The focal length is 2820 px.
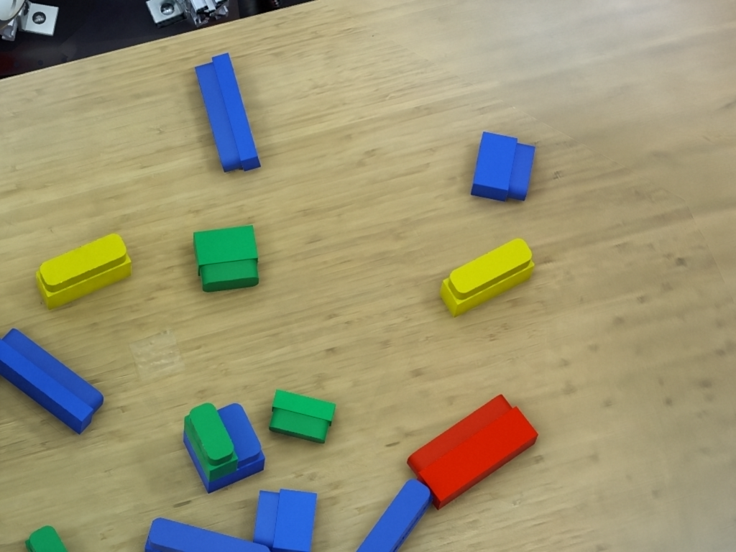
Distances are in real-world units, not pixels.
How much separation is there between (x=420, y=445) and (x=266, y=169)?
35.1cm

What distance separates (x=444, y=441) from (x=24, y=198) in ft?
1.713

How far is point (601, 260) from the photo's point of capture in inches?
119.41

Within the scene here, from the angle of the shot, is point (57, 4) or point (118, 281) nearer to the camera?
point (118, 281)

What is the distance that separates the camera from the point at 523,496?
9.601ft

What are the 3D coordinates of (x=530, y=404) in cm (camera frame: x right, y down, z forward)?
(17.0, 13.5, 296.5)

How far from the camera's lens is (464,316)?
9.833 ft

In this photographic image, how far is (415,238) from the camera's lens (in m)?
3.027

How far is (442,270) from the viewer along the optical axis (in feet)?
9.893

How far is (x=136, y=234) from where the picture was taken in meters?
3.006

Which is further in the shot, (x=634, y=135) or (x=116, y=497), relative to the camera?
(x=634, y=135)

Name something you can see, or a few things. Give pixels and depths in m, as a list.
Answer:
- short blue block [495, 182]: 3.024 m
- yellow block [471, 280]: 2.950 m
- red block [491, 440]: 2.913 m
- green block [230, 264]: 2.968 m
- long blue block [21, 361]: 2.908 m

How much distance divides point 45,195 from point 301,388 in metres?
0.347

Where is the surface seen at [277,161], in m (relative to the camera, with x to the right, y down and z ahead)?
(-0.097, -0.124, 3.050)

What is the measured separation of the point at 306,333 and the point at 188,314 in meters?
0.126

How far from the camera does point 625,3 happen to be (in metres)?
3.153

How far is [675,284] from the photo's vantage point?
3.029m

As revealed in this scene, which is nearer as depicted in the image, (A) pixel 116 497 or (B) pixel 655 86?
(A) pixel 116 497
